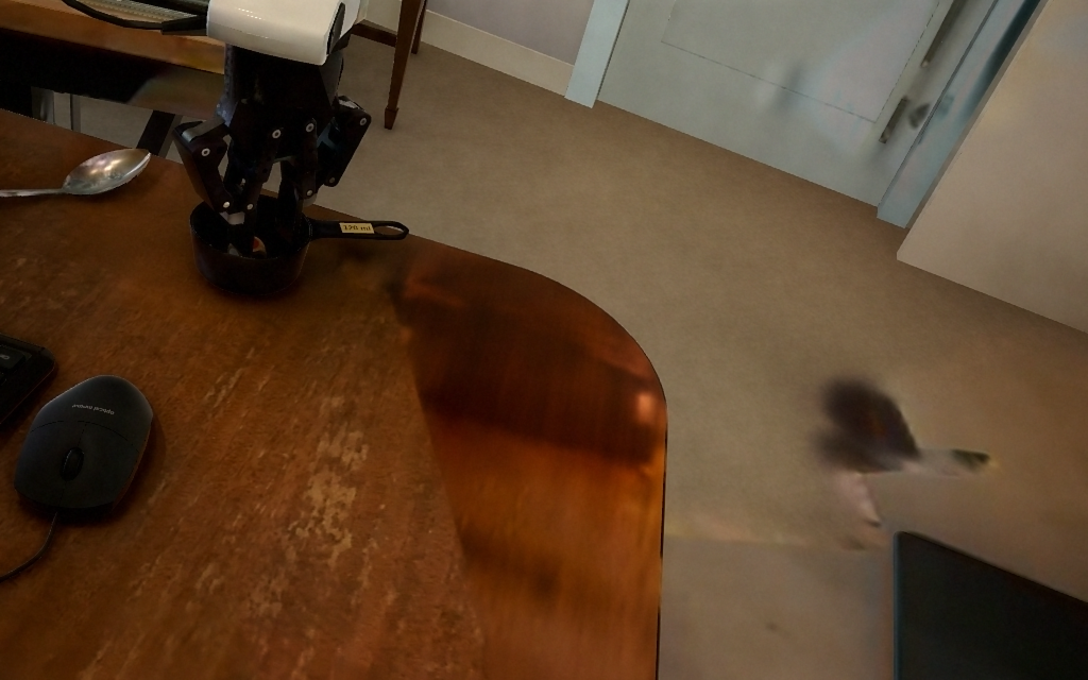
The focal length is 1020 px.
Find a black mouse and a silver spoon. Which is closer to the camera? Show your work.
Black mouse: pixel (95, 434), depth ≈ 57.3 cm
Silver spoon: pixel (120, 167), depth ≈ 79.7 cm
Compare the depths: 57.3 < 79.7
Closer to the camera: black mouse
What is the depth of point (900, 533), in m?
1.86
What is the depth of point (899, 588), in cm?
175.3
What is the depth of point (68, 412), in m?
0.58
